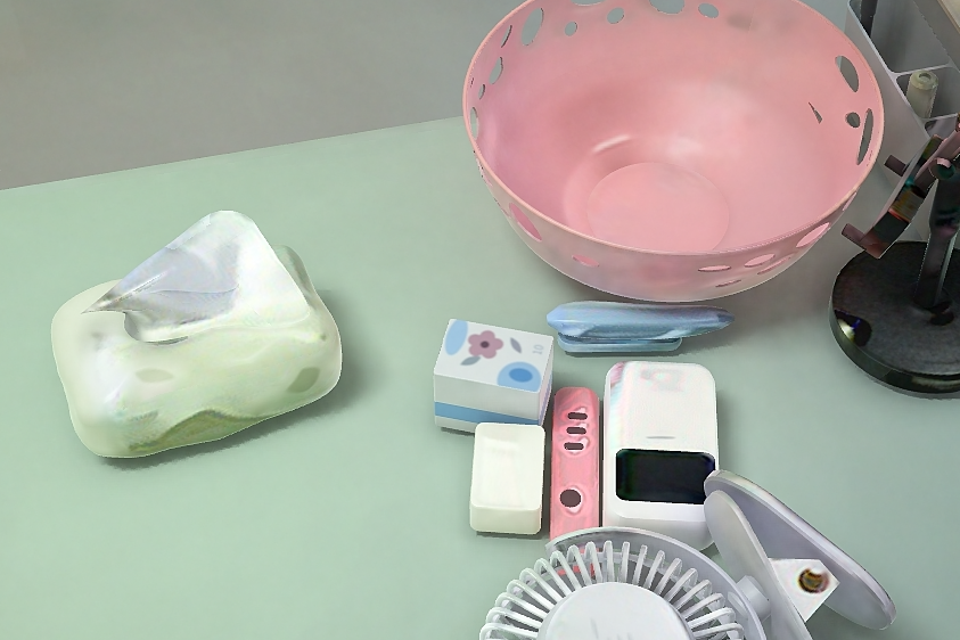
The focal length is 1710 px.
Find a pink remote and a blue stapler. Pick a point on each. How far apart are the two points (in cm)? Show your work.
Pink remote: pixel (572, 429), depth ≈ 103.2 cm
Blue stapler: pixel (581, 317), depth ≈ 106.2 cm
Difference across the image ≈ 6.8 cm
Depth difference = 106.2 - 103.2 = 3.0 cm
Total distance = √(difference across the image² + depth difference²) = √(6.8² + 3.0²) = 7.4 cm
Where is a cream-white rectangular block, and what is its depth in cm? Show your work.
Position in the image: (498, 494)
Opposite edges: (504, 532), (510, 423)
Apparent size = √((510 - 504)² + (532 - 423)²) = 109 px
Real size ≈ 6.5 cm
Distance = focal length · real size / apparent size = 1710 · 6.5 / 109 = 102.0 cm
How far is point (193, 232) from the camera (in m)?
1.022
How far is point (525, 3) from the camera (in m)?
1.133
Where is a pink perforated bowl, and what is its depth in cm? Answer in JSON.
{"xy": [623, 116], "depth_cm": 118.6}
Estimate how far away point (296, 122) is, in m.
1.803
